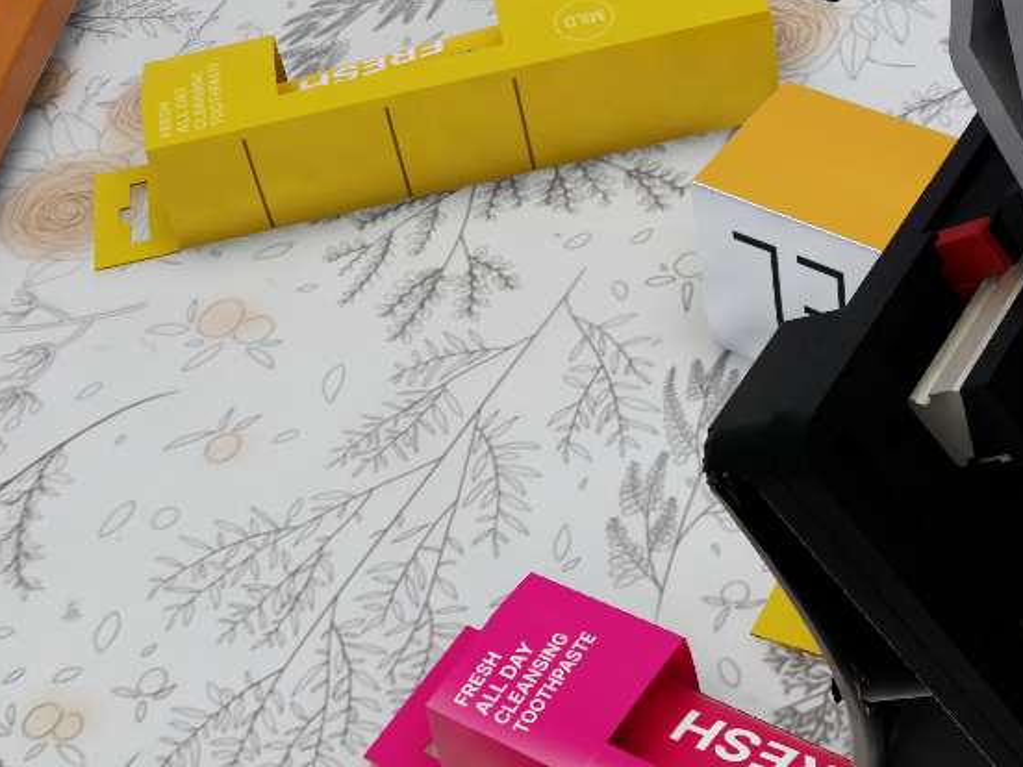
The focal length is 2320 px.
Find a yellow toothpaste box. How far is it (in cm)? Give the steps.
Pixel: (543, 91)
Edges: (148, 160), (770, 18)
Apparent size = √((770 − 148)² + (160 − 18)²) = 638 px
Physical size ≈ 15.2 cm
Depth = focal length × physical size / apparent size = 2320 × 15.2 / 638 = 55.3 cm
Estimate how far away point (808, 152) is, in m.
0.48
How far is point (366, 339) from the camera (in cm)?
54.4
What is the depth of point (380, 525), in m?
0.50
